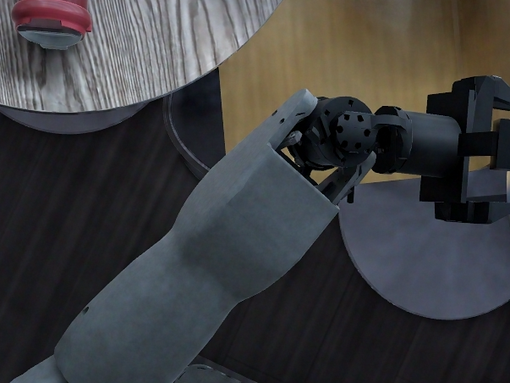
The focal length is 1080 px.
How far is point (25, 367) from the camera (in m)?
2.239
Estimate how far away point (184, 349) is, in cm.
95.3
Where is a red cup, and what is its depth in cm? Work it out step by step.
Position in the image: (41, 14)
Opposite edges: (10, 13), (89, 13)
Size in pixels = 89 − 10 = 79 px
Real size ≈ 8.3 cm
Distance = focal length × real size / size in pixels = 1080 × 8.3 / 79 = 113.5 cm
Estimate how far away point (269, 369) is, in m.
2.296
